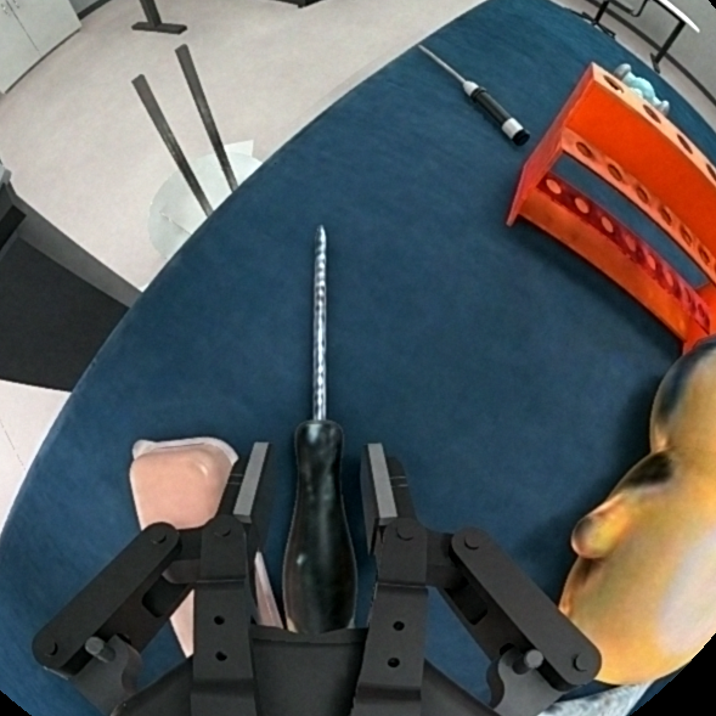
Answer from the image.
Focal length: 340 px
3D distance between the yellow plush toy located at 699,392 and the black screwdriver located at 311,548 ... 191 mm
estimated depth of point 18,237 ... 152 mm
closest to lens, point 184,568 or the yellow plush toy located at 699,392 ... point 184,568
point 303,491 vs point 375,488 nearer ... point 375,488
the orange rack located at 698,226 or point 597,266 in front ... the orange rack located at 698,226
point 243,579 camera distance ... 69 mm
